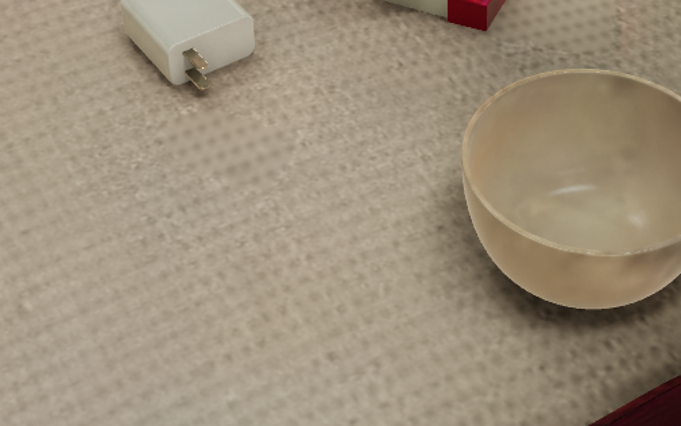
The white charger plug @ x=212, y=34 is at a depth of 77.4 cm.
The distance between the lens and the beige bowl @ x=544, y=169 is 71.4 cm.
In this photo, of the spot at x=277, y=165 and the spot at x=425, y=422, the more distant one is the spot at x=277, y=165.
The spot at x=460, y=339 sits 66.6 cm from the camera.
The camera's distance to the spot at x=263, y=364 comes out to 65.9 cm.
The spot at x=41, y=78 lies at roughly 79.0 cm from the camera.
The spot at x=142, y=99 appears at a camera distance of 77.8 cm.
